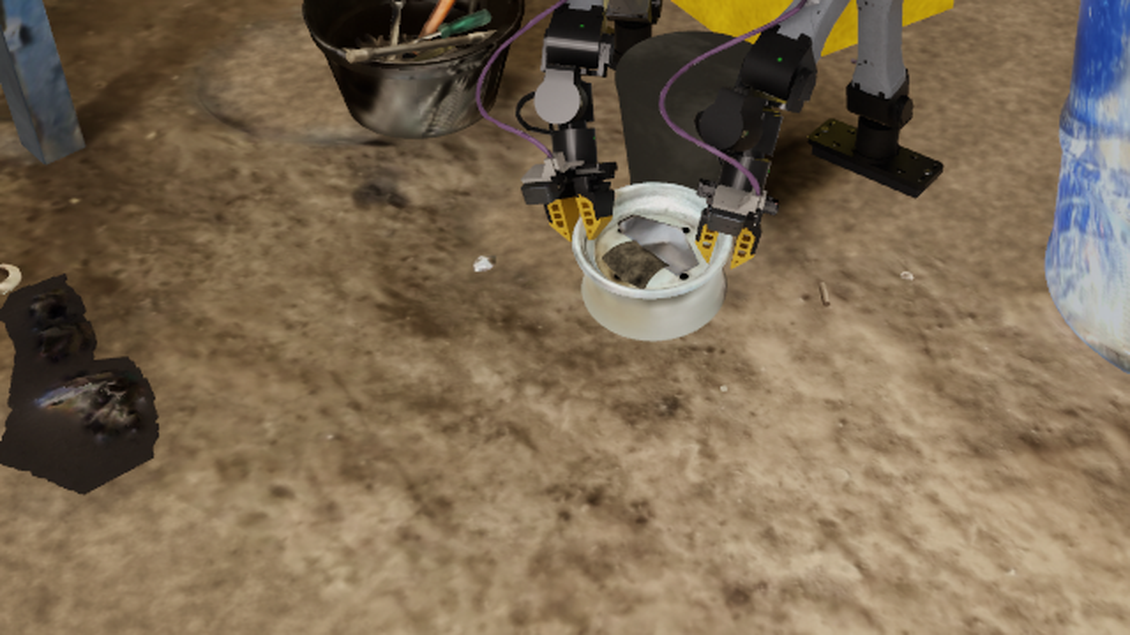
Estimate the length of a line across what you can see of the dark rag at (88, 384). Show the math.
Actual size ≈ 18.2 cm
Opposite edges: (10, 384), (150, 384)
Size in the image = 150 - 10 = 140 px
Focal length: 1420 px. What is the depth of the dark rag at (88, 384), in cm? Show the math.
Depth = focal length × actual size / size in the image = 1420 × 18.2 / 140 = 184.6 cm
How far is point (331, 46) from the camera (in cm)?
210.5
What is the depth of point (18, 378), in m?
1.824
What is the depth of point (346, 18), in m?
2.302
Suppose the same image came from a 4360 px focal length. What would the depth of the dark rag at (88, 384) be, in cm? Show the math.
Depth = focal length × actual size / size in the image = 4360 × 18.2 / 140 = 566.8 cm
